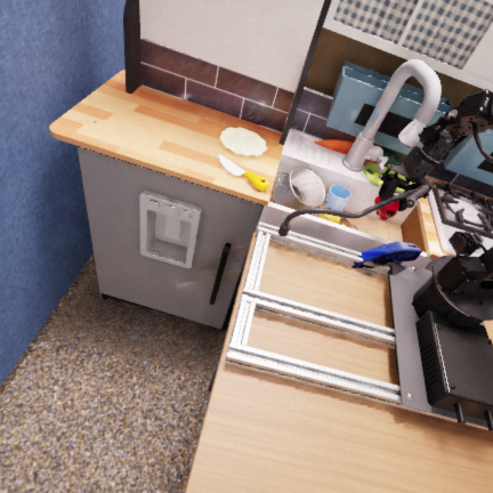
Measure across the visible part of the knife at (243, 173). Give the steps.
True size ≈ 10.9 cm
Edges: (219, 160), (268, 187)
Size in the image = √((268 − 219)² + (187 − 160)²) = 56 px
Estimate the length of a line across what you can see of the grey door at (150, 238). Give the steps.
True size ≈ 33.8 cm
Edges: (88, 218), (241, 267)
Size in the image = √((241 − 88)² + (267 − 218)²) = 161 px
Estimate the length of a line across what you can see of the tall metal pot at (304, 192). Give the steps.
True size ≈ 10.9 cm
Edges: (274, 195), (322, 181)
Size in the image = √((322 − 274)² + (195 − 181)²) = 50 px
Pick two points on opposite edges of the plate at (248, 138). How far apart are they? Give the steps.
True size ≈ 9.3 cm
Edges: (220, 136), (265, 146)
Size in the image = √((265 − 220)² + (146 − 136)²) = 46 px
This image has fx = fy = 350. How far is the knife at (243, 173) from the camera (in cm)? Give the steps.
Distance = focal length × true size ÷ size in the image = 350 × 10.9 ÷ 56 = 68.1 cm
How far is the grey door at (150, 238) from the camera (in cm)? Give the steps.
Distance = focal length × true size ÷ size in the image = 350 × 33.8 ÷ 161 = 73.5 cm
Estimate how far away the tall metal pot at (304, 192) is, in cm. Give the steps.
Distance = focal length × true size ÷ size in the image = 350 × 10.9 ÷ 50 = 76.3 cm
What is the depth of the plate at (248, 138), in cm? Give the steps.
Distance = focal length × true size ÷ size in the image = 350 × 9.3 ÷ 46 = 70.8 cm
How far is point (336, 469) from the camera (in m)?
0.383
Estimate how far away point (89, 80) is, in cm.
74.2
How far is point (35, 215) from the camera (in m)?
0.699
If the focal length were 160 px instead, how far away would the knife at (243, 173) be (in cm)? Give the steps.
Distance = focal length × true size ÷ size in the image = 160 × 10.9 ÷ 56 = 31.1 cm
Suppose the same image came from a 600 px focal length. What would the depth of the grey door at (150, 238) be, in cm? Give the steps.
Distance = focal length × true size ÷ size in the image = 600 × 33.8 ÷ 161 = 126.0 cm
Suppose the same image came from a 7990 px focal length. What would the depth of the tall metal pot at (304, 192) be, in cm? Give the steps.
Distance = focal length × true size ÷ size in the image = 7990 × 10.9 ÷ 50 = 1741.8 cm
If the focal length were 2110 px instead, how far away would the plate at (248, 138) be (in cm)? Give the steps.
Distance = focal length × true size ÷ size in the image = 2110 × 9.3 ÷ 46 = 426.6 cm
